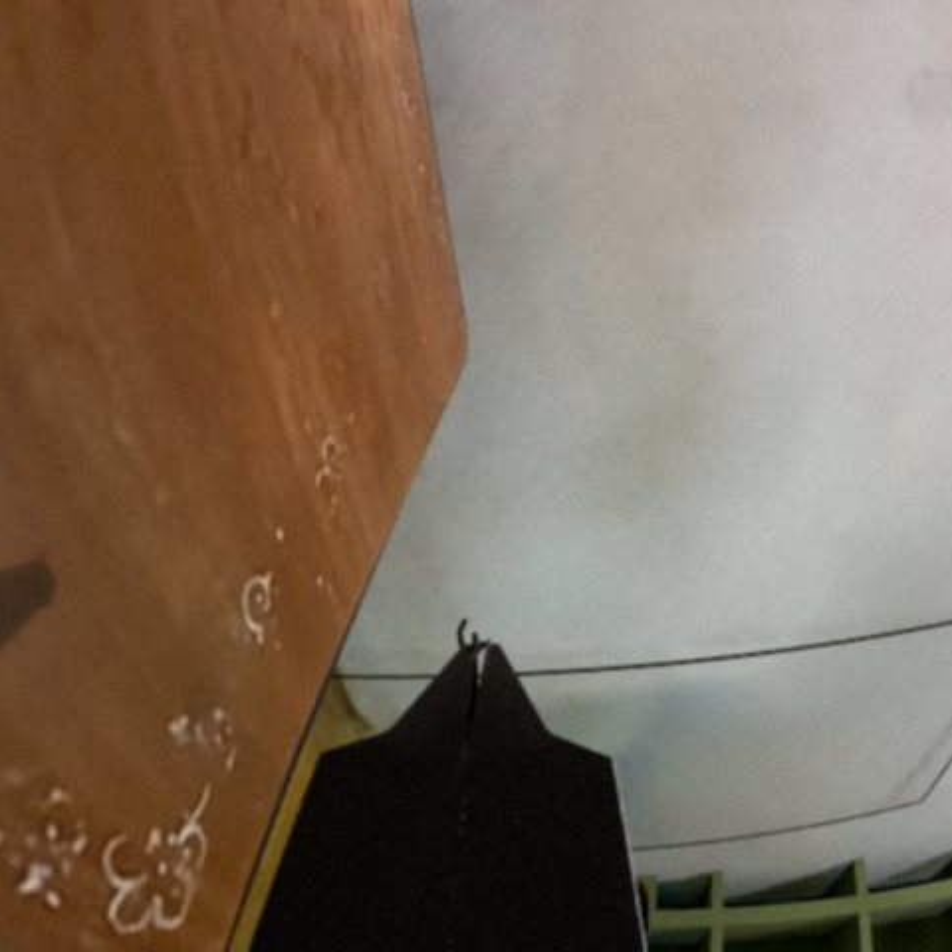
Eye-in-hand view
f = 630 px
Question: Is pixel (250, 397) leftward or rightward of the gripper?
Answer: left

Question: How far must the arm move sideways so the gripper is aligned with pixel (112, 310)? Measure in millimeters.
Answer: 85 mm to the left

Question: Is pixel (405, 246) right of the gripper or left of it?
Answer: left

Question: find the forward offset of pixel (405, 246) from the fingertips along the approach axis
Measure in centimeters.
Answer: 25.2 cm

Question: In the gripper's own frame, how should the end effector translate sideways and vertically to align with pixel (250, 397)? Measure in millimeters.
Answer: 73 mm to the left, then 24 mm up

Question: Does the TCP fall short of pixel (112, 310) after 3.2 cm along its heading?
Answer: yes

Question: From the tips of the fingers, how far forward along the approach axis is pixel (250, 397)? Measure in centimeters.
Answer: 9.9 cm

